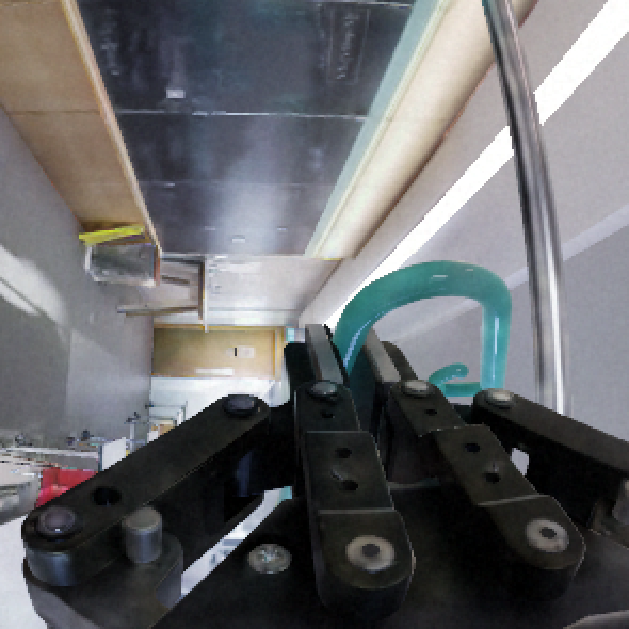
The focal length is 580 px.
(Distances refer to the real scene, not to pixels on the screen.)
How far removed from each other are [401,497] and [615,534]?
42mm

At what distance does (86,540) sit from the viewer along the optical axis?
0.076 meters

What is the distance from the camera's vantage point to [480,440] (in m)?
0.102

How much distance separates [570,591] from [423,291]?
0.075 metres

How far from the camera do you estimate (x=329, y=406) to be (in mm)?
120

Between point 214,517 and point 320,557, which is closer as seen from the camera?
point 320,557

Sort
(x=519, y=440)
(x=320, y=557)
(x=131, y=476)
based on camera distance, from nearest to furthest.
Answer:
(x=320, y=557)
(x=131, y=476)
(x=519, y=440)

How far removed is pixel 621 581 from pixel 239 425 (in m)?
0.074

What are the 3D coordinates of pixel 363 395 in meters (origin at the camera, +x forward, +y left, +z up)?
(0.147, -0.013, -0.020)

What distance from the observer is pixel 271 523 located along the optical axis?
0.089 meters

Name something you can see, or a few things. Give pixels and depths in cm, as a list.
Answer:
- metal clothes rack [502, 30]: 38.7 cm

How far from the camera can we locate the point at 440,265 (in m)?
0.133

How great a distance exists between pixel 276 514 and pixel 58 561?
0.114 ft

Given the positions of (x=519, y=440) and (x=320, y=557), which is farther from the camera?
(x=519, y=440)

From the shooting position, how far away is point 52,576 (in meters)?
0.074

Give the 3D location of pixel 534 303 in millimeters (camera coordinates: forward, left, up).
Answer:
(364, -143, 4)

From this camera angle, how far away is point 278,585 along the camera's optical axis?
0.247ft

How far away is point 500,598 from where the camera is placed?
7.4 cm
